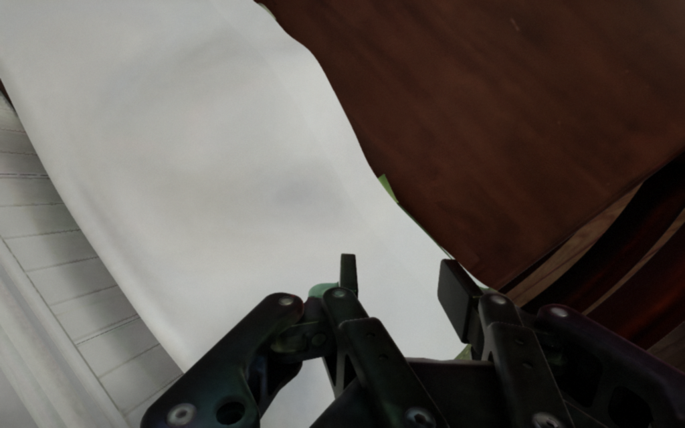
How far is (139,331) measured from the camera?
44.0 centimetres

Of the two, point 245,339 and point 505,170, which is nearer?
point 245,339

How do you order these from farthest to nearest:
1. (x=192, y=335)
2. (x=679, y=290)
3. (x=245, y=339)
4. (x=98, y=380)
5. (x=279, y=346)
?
(x=98, y=380) > (x=679, y=290) > (x=192, y=335) > (x=279, y=346) > (x=245, y=339)

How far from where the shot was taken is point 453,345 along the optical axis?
0.922 ft

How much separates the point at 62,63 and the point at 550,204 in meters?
0.451

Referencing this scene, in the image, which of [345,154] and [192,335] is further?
[345,154]

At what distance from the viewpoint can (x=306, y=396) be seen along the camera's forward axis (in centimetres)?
24.7

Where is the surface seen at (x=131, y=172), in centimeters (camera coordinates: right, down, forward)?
(-17.0, -3.3, 27.1)

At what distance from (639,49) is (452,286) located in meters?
0.323

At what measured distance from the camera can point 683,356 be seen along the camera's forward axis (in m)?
0.936

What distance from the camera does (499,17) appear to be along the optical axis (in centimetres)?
33.1

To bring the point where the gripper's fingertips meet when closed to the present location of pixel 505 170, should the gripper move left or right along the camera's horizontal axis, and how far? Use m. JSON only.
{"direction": "right", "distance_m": 0.139}

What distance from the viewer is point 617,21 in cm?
30.5

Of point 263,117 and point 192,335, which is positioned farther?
point 263,117

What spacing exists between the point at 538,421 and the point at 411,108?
335mm

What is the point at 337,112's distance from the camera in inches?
12.18

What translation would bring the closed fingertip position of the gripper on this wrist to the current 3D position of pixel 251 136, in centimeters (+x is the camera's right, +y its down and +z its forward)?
(-10.3, -9.5, 11.7)

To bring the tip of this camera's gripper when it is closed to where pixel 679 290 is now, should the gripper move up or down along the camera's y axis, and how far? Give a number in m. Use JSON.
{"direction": "down", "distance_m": 0.032}

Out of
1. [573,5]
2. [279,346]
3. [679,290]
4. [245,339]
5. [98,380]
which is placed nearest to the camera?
[245,339]

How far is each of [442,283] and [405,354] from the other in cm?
14.1

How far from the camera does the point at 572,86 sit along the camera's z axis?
1.044 feet

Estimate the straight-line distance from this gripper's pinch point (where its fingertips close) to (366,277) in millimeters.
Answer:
138

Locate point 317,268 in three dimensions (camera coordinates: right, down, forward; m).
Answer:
(-0.022, 0.049, 0.299)

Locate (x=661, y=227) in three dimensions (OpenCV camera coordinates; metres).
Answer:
(0.328, 0.013, 0.346)

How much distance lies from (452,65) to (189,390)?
14.32 inches

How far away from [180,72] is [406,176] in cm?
24.0

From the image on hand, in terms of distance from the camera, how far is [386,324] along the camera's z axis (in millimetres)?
285
